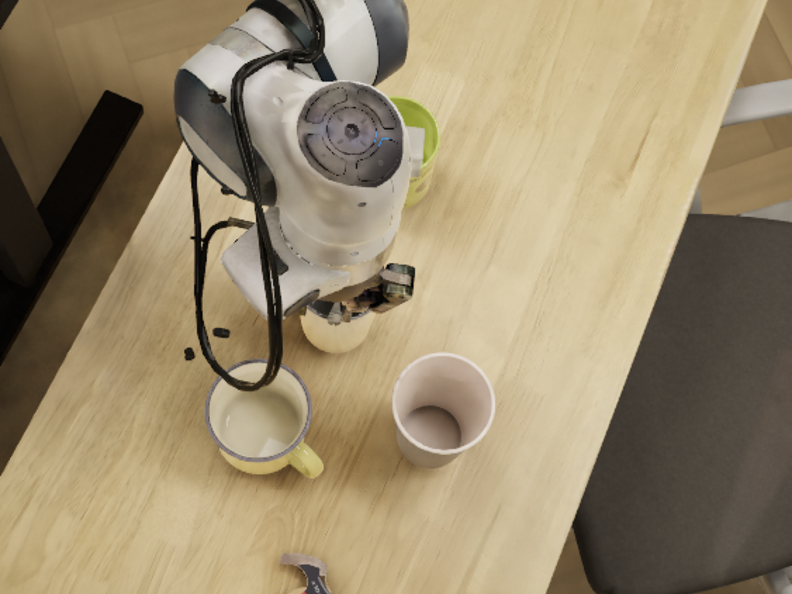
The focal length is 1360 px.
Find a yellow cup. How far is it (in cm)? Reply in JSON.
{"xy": [256, 430], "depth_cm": 130.8}
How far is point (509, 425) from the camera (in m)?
1.34
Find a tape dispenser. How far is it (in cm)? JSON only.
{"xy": [313, 569], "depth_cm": 126.0}
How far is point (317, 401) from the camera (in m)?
1.33
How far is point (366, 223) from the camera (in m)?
0.90
